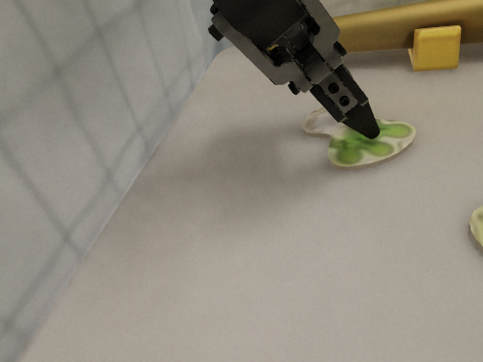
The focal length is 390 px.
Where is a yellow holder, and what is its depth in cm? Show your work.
Pixel: (428, 51)
Edge pixels: (433, 27), (436, 69)
Size in pixels = √((436 - 433)² + (69 - 27)²) = 42 px
Real size ≈ 3.2 cm
Depth = focal length · real size / size in pixels = 390 · 3.2 / 42 = 29.7 cm
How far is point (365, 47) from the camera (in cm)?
31.1
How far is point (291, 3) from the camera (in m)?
0.153
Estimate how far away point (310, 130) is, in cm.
25.6
